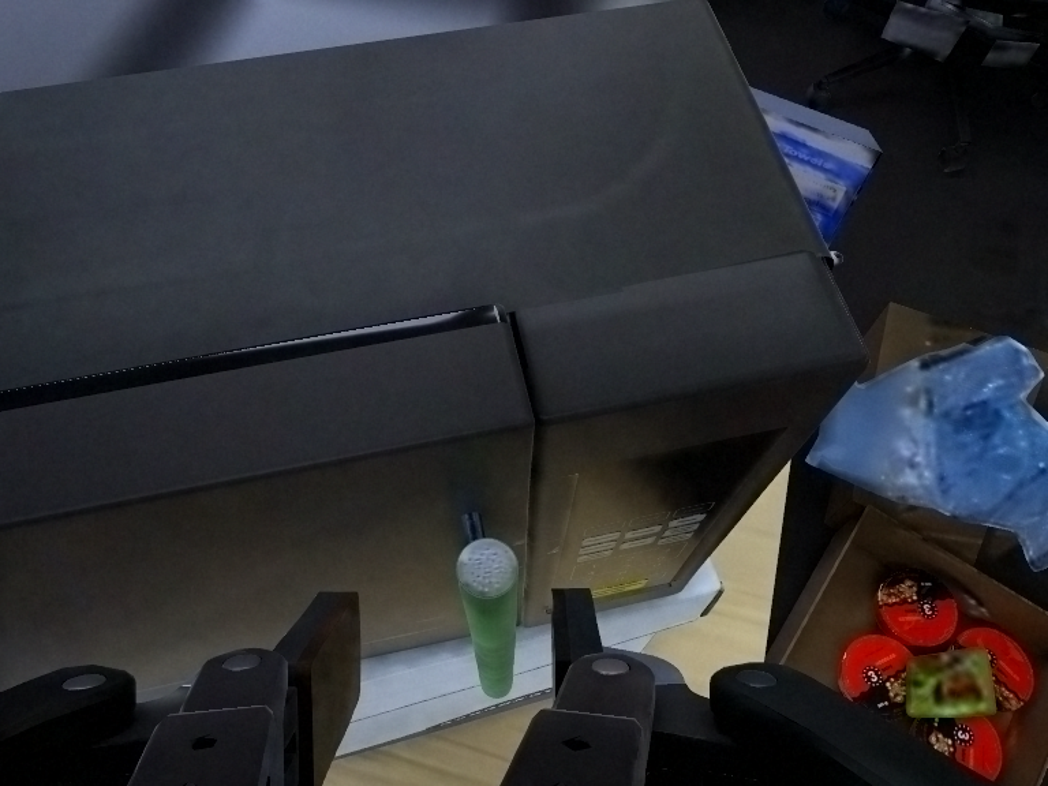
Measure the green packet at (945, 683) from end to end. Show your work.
Actual size ≈ 14.6 cm
Opposite edges: (906, 686), (991, 680)
Size in the image = √((991 − 906)² + (686 − 680)²) = 85 px
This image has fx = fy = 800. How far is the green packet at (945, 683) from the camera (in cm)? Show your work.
Depth = focal length × actual size / size in the image = 800 × 14.6 / 85 = 137.4 cm
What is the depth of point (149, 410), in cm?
17.1
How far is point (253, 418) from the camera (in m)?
0.170
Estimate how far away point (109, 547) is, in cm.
18.2
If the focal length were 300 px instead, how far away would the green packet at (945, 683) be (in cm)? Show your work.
Depth = focal length × actual size / size in the image = 300 × 14.6 / 85 = 51.5 cm
